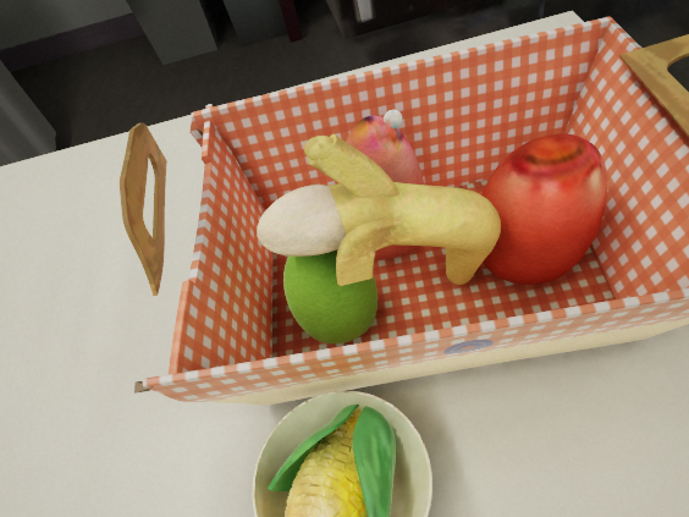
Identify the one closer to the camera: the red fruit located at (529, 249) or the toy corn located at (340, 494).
toy corn
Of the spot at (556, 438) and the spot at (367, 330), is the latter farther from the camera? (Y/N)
Y
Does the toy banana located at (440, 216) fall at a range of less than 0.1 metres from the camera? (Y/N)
N
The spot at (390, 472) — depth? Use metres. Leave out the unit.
0.218
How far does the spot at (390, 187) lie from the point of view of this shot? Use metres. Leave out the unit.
0.209
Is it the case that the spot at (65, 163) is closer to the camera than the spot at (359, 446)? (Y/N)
N
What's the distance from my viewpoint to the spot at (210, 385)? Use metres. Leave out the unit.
0.197
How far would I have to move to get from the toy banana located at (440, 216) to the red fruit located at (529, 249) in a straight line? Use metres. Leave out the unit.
0.070
